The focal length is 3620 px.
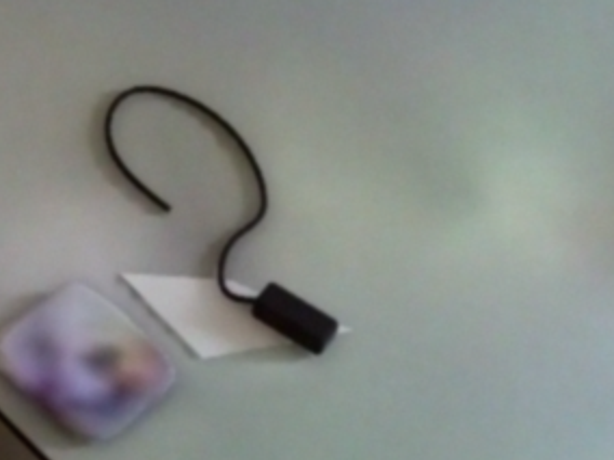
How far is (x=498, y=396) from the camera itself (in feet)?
9.757

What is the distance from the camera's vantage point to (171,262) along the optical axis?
3.011 m

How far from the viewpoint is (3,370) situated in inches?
114.80

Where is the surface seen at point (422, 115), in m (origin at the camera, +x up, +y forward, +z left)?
(0.099, 3.140, -0.100)

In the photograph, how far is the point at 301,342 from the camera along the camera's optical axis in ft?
9.732

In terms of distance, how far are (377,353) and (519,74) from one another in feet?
1.100

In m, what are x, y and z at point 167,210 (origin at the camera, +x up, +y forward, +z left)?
(0.016, 3.036, 0.117)

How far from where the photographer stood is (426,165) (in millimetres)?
3108

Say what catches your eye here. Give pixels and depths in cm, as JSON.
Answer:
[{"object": "black charger", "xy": [271, 303], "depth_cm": 296.9}, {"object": "mottled purple-white block", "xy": [81, 348], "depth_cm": 292.8}, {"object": "white paper scrap", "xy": [212, 327], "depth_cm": 297.5}]

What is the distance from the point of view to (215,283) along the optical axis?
9.846 ft

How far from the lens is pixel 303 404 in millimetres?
2944

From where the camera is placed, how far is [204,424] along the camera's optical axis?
2.920 meters
